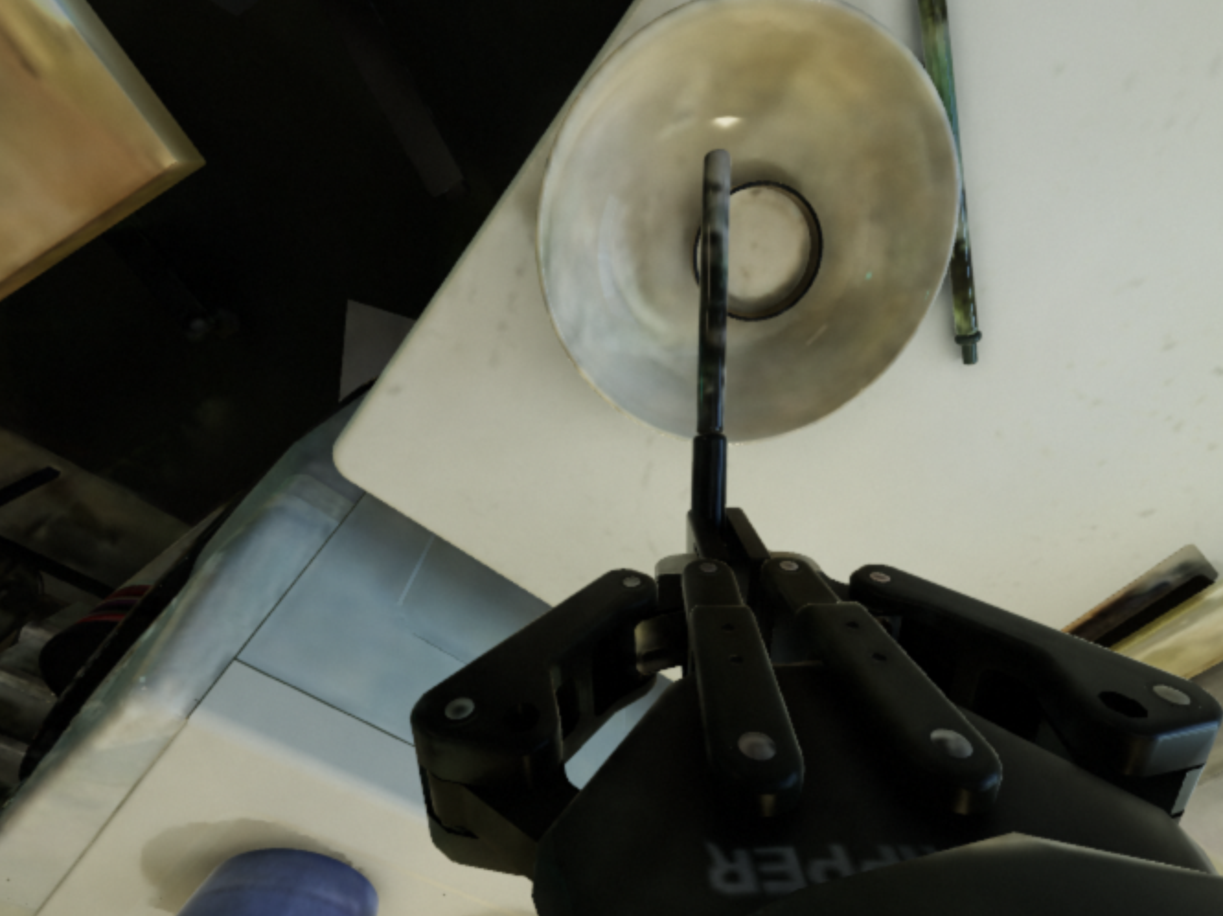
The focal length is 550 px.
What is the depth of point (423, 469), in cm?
27.6
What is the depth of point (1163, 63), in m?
0.200
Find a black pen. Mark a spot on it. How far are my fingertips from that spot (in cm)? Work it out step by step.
Where the fingertips would meet: at (716, 538), depth ≈ 17.3 cm
Black pen: at (705, 501), depth ≈ 16.0 cm
Forward = object depth − fingertip depth = 16.0 − 17.3 = -1.3 cm
Right of the fingertips ≈ -0.4 cm
Down from the fingertips ≈ -1.1 cm
Straight-line distance = √(forward² + right² + down²) = √((-1.3)² + (-0.4)² + (-1.1)²) = 1.7 cm
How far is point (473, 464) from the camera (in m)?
0.275
